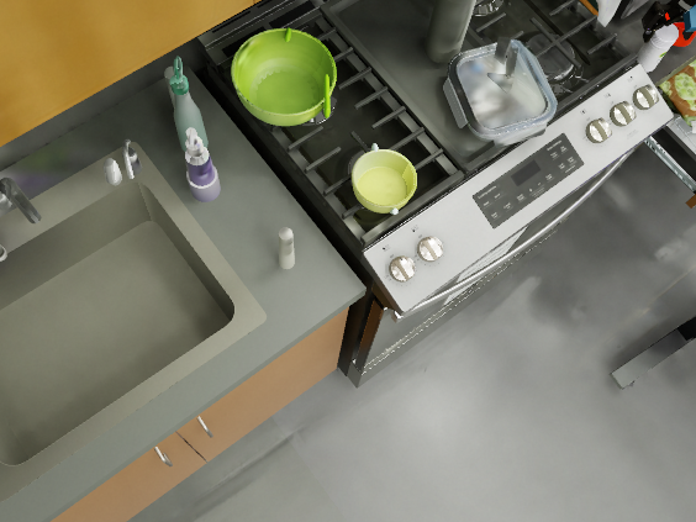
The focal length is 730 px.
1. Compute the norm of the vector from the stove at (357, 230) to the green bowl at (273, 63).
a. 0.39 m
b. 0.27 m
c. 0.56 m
a.
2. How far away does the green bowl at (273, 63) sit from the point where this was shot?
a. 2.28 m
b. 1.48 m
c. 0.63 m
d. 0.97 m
b.
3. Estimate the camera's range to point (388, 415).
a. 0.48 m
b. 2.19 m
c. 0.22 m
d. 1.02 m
b.
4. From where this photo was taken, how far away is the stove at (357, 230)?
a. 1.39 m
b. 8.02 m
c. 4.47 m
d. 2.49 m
a.
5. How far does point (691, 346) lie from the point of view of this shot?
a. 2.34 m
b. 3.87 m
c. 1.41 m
a.
